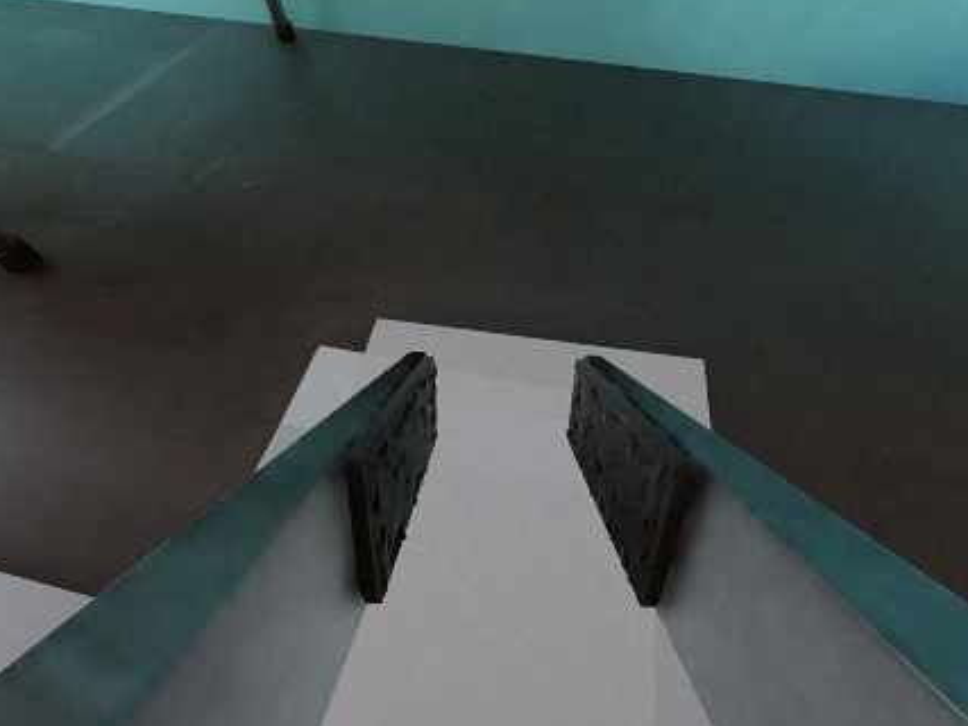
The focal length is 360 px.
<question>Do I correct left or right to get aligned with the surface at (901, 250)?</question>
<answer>Right!</answer>
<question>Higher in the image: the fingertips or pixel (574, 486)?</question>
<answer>The fingertips are higher in the image.</answer>
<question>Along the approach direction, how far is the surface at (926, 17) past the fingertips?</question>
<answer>235 mm ahead.</answer>
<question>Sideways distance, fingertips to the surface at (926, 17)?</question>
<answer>For the surface at (926, 17): 289 mm to the right.</answer>
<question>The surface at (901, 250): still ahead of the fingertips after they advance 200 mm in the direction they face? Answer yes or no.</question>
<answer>No</answer>
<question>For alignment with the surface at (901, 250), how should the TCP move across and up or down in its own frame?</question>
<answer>Aligning the claw with the surface at (901, 250) in the end effector's frame takes 218 mm to the right and 40 mm up.</answer>
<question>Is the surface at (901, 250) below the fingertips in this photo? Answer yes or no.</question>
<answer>No.</answer>
